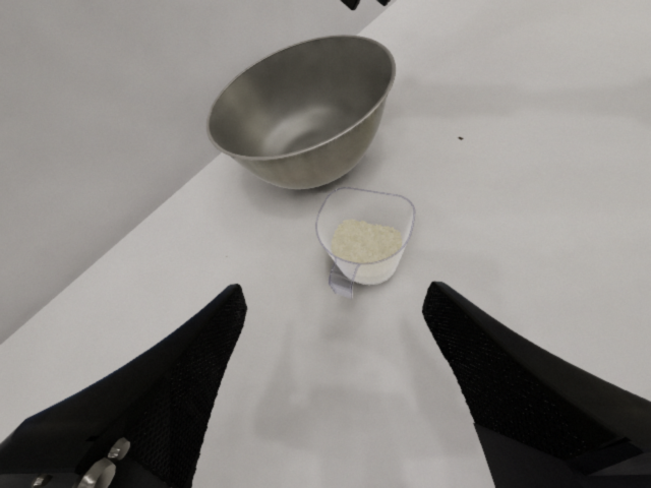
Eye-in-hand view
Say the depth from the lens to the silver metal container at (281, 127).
around 0.324 m
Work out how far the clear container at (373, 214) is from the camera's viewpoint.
around 0.177 m
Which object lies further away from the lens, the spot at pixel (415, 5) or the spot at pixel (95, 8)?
the spot at pixel (415, 5)
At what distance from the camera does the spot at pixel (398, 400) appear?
around 0.159 m
